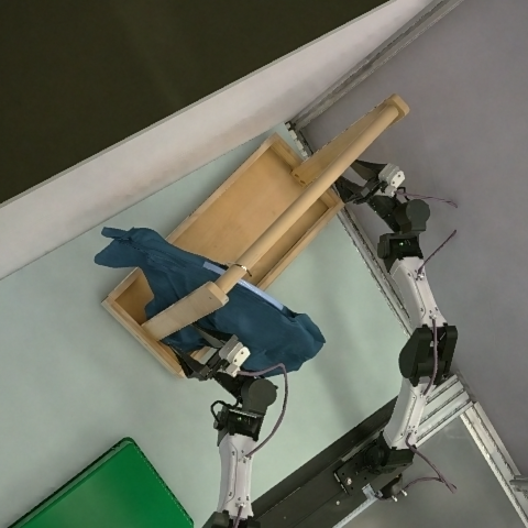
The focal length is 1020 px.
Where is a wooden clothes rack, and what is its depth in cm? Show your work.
Pixel: (235, 224)
Endpoints: (139, 342), (377, 104)
Span in pixels = √((377 − 139)² + (342 − 104)²) = 337 px
True span ≈ 72.5 cm
Depth = focal length × true span / span in pixels = 1020 × 72.5 / 337 = 219.4 cm
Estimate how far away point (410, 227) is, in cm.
215.2
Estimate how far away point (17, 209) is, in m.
1.370
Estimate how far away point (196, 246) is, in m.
2.322
